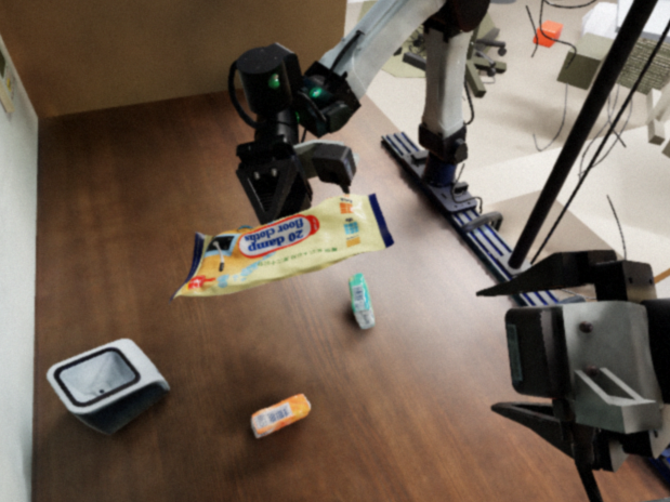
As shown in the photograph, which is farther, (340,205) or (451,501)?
(451,501)

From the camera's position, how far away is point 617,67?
0.562 meters

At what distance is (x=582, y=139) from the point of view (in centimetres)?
63.2

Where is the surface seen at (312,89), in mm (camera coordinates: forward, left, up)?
(616, 30, 214)

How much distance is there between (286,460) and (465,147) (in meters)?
0.619

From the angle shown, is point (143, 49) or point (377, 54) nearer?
point (377, 54)

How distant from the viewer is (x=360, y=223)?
0.466 metres

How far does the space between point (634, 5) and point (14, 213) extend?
91.7 centimetres

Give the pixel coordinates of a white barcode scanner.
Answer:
[100,383]

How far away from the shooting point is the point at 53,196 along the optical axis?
0.920 meters

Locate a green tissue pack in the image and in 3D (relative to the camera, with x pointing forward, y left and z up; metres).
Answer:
[367,319], at (0.722, -0.050, -0.106)

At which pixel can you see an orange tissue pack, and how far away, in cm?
(287, 409), 59.0 cm

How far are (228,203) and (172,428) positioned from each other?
0.455m

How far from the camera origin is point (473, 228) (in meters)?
0.879

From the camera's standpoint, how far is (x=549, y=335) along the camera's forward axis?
21.4 cm

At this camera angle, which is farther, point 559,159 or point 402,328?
point 402,328

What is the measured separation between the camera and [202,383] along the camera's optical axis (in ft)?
2.178

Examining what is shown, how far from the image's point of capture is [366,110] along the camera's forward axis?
1209mm

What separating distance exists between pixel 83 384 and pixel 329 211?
398mm

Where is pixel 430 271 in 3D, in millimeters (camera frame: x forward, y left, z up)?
(835, -170, -36)
